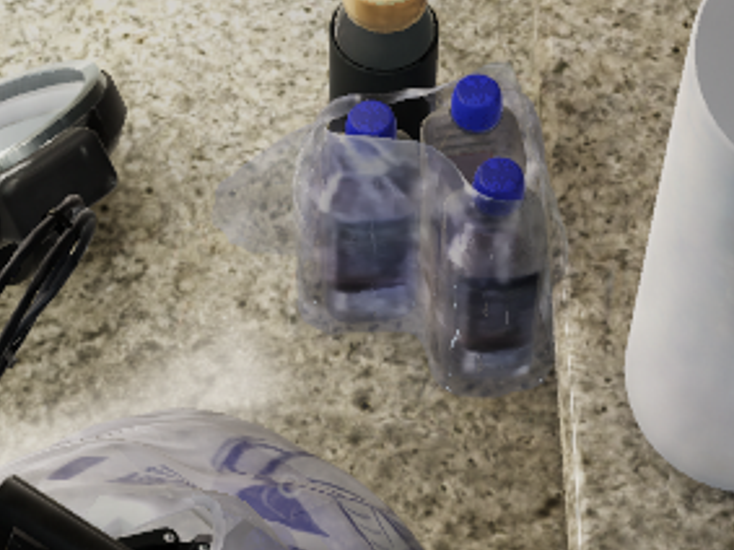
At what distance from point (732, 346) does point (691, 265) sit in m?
0.051

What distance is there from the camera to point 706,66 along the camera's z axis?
1151mm

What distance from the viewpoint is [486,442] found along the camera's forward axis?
1.501m

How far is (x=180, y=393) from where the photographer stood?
1519mm

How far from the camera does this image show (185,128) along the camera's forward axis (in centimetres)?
164.2

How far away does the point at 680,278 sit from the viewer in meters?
1.230

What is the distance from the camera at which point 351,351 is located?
153.9 cm

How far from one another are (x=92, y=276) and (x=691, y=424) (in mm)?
453

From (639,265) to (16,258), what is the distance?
0.509 meters

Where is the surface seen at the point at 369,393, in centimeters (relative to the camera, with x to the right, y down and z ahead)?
(0.2, 7.6, 152.1)

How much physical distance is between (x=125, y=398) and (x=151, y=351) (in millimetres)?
39

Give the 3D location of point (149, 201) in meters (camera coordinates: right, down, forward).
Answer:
(-0.148, -0.050, 1.606)

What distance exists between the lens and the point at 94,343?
5.052ft

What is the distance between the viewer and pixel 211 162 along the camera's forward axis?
162.6cm

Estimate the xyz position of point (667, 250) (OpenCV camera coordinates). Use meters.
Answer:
(0.155, -0.013, 1.236)

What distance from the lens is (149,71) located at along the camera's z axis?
167.1cm
